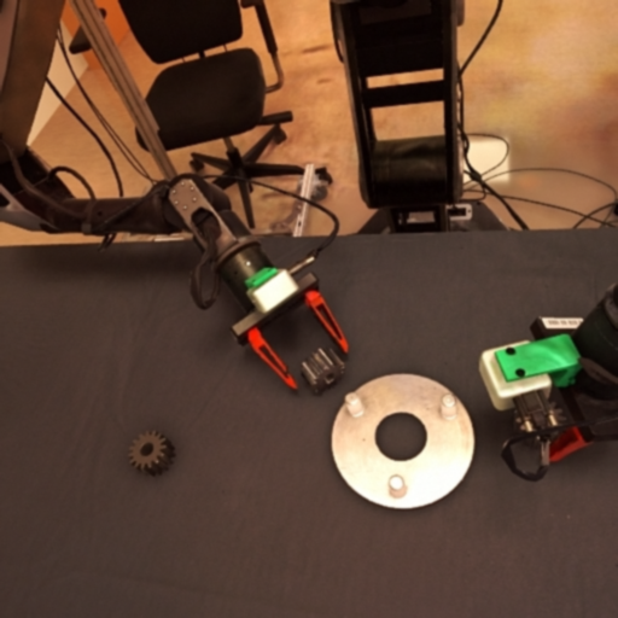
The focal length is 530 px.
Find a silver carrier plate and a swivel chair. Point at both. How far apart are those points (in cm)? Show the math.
Silver carrier plate: pixel (435, 481), depth ≈ 49.0 cm
Swivel chair: pixel (214, 82), depth ≈ 177.9 cm
Gap across the image ≈ 100.8 cm
Depth gap = 177.9 − 49.0 = 128.9 cm
Straight-line distance = √(gap across the image² + depth gap²) = √(100.8² + 128.9²) = 163.6 cm
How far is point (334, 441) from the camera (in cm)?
53.6
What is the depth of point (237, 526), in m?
0.517
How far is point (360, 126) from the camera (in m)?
0.883
